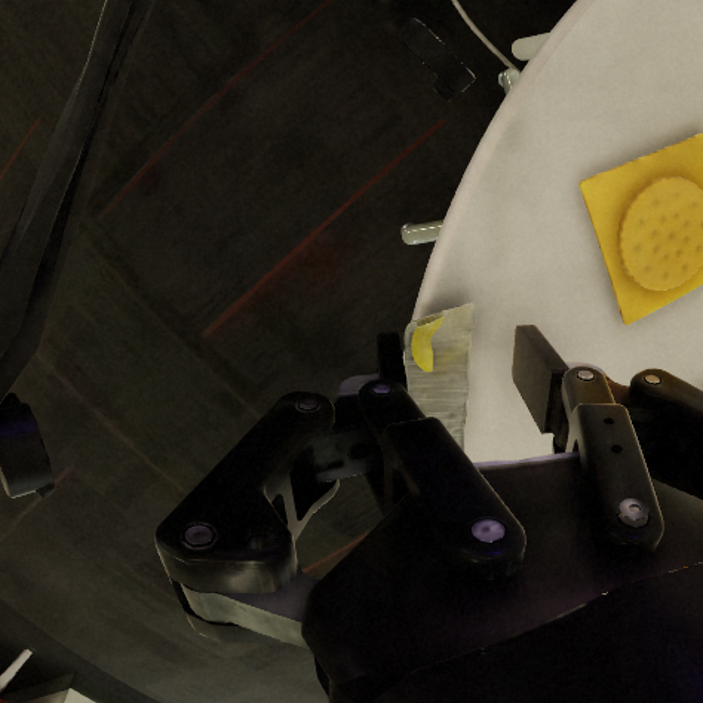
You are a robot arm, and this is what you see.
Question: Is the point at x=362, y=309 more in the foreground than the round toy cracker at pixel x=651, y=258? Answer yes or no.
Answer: No.

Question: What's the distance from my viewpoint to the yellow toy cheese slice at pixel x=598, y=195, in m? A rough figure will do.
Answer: Close to 0.16m.

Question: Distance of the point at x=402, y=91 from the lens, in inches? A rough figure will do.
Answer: About 31in.

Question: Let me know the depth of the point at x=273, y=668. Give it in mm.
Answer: Depth: 1559mm.

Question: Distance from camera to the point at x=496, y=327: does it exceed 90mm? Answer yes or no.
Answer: Yes.

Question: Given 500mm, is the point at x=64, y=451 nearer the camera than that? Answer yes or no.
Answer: No.

